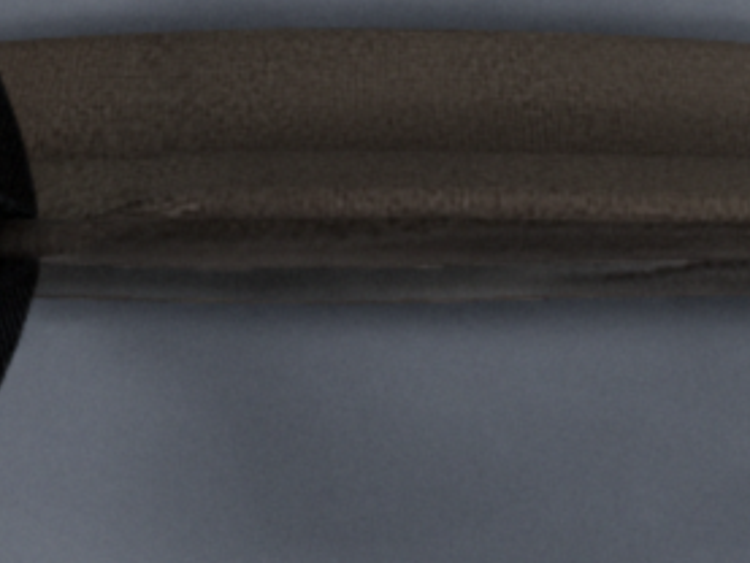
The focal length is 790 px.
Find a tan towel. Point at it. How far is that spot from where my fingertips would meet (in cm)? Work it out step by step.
Where the fingertips would meet: pixel (16, 237), depth ≈ 19.8 cm
Tan towel: pixel (288, 161), depth ≈ 21.6 cm
Ahead = object depth - fingertip depth = 21.6 - 19.8 = 1.8 cm
Right of the fingertips ≈ 7.2 cm
Down from the fingertips ≈ -2.1 cm
Distance = √(ahead² + right² + down²) = √(1.8² + 7.2² + (-2.1)²) = 7.7 cm
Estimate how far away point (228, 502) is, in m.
0.249
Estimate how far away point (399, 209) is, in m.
0.191
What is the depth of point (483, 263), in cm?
23.7
